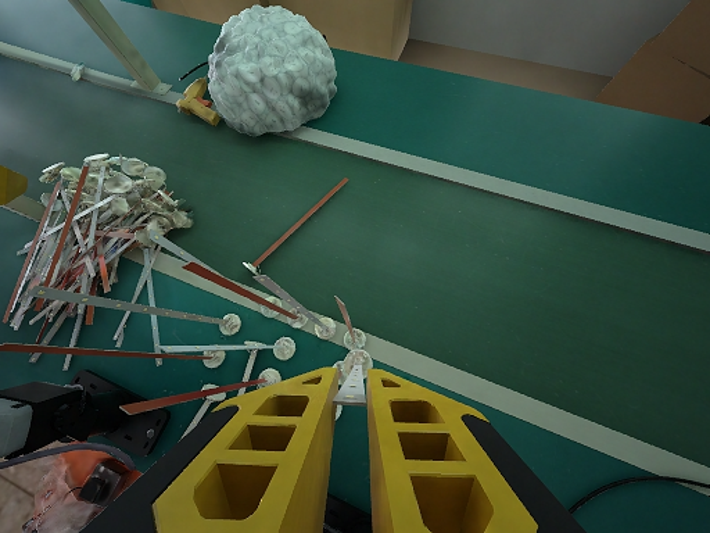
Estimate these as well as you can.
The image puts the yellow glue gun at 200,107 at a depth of 654 mm.
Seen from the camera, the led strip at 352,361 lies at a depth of 355 mm.
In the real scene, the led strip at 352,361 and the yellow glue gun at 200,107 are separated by 731 mm, point to point.
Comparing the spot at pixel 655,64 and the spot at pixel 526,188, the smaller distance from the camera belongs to the spot at pixel 526,188.
